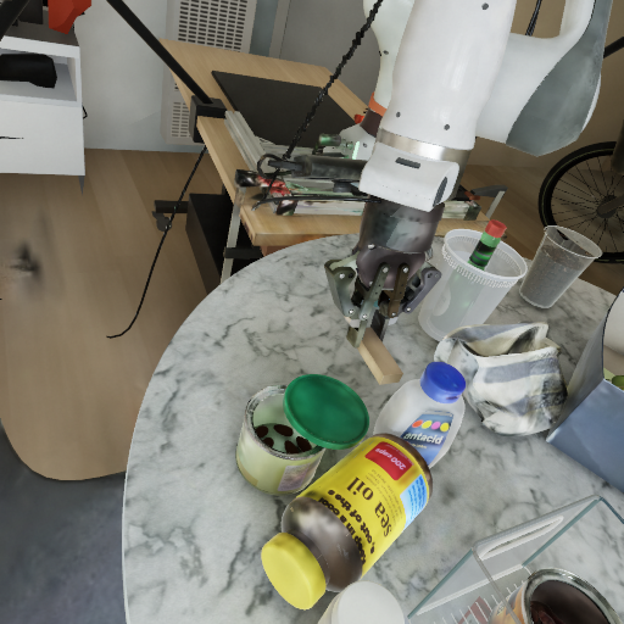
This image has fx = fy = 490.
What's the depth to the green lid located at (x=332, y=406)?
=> I'd say 48.1 cm.
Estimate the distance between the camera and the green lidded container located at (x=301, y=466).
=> Close to 44.3 cm.
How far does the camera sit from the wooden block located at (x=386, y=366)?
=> I'd estimate 51.9 cm.
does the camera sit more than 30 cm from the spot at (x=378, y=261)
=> yes
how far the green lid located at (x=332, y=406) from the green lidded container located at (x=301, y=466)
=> Somewhere around 6.7 cm.
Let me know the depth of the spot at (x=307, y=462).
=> Around 44.3 cm.
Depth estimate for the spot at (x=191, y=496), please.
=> 44.7 cm from the camera.
